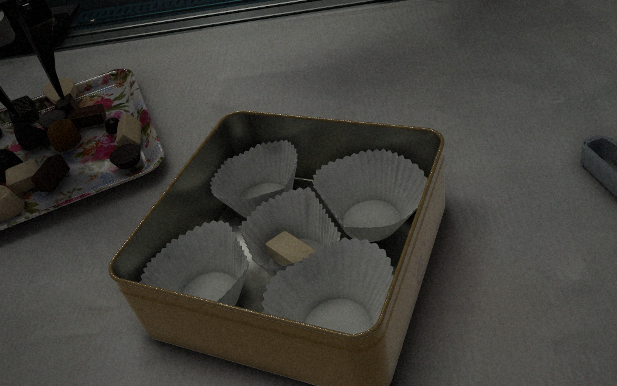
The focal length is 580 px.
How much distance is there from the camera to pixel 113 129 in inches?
22.44

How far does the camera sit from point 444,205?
421 mm

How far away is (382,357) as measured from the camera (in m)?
0.31

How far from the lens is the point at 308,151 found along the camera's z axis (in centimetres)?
45.8

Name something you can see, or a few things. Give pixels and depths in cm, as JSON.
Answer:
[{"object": "cream bar chocolate", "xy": [129, 136], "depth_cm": 53.5}, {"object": "white paper cup", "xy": [385, 195], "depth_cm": 43.7}, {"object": "round caramel brown chocolate", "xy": [64, 132], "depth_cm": 55.6}]

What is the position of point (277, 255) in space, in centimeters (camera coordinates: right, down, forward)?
(-2.1, 4.3, 39.9)

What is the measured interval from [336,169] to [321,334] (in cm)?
16.6

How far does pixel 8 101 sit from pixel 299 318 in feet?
1.09

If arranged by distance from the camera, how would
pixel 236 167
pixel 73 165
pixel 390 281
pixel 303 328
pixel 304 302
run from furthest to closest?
pixel 73 165
pixel 236 167
pixel 304 302
pixel 390 281
pixel 303 328

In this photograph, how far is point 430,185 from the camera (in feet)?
1.18

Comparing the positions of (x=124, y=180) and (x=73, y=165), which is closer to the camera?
(x=124, y=180)

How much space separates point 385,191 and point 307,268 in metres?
0.10

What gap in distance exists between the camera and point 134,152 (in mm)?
519

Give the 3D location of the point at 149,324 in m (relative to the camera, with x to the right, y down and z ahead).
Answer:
(-0.102, 0.085, 0.370)

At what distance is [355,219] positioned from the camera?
431 millimetres

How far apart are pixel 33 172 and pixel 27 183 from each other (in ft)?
0.04

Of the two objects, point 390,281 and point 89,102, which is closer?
point 390,281

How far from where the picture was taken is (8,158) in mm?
537
